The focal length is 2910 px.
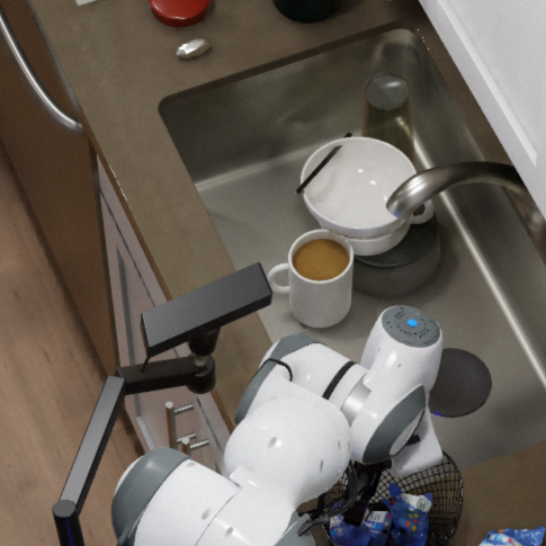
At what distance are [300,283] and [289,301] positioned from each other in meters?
0.093

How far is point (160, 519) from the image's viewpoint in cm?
287.6

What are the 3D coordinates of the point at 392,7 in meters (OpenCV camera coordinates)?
(0.168, -0.374, 4.097)

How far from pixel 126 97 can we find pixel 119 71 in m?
0.047

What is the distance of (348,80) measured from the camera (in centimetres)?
415.6

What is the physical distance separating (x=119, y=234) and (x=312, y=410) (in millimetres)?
1218

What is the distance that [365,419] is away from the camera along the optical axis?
10.535ft

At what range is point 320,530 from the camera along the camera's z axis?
3.614 metres

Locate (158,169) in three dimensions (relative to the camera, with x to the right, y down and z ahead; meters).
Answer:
(-0.155, -0.140, 3.942)

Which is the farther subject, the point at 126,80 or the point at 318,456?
the point at 126,80

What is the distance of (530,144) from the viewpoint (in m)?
3.142

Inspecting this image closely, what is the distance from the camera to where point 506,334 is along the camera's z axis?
404.0cm

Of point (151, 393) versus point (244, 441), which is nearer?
point (244, 441)

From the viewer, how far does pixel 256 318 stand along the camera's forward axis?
149.58 inches

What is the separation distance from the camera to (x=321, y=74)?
4121mm

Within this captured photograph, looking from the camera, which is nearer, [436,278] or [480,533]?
[480,533]

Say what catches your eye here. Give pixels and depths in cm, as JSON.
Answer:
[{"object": "white cup", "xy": [311, 274], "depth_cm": 397.7}, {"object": "white bowl", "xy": [363, 176], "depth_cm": 404.9}]

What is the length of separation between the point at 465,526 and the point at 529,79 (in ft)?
2.462
